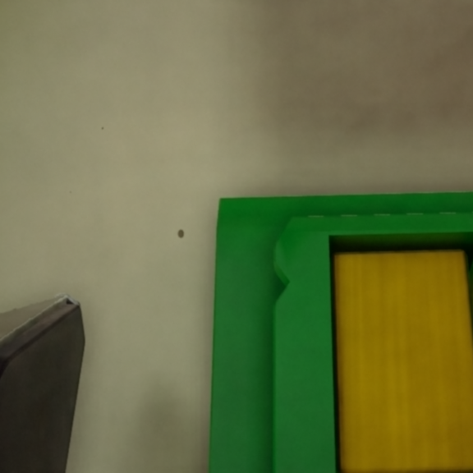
gripper aim correction toward the spot at pixel (145, 100) ... Left 2.9 centimeters, then up 1.5 centimeters.
approach-axis distance from the fingertips to the spot at pixel (142, 304) ... 1.7 centimeters.
the spot at pixel (145, 100) ahead of fingertips along the gripper's axis ... 4.4 centimeters.
